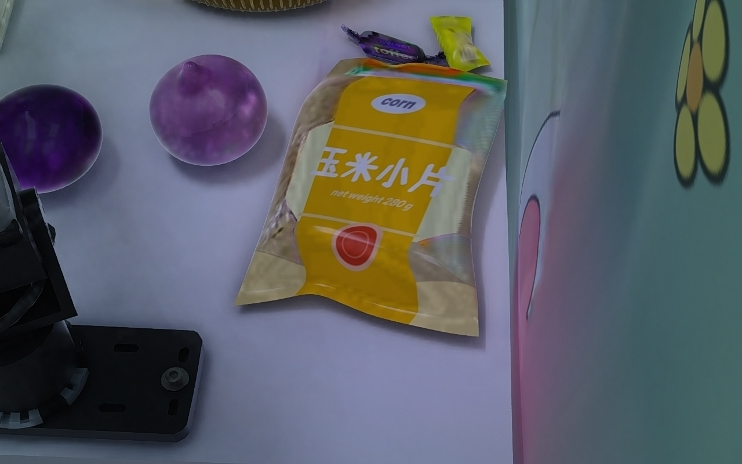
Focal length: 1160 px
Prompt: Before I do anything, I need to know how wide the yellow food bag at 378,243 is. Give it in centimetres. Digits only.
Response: 12.7

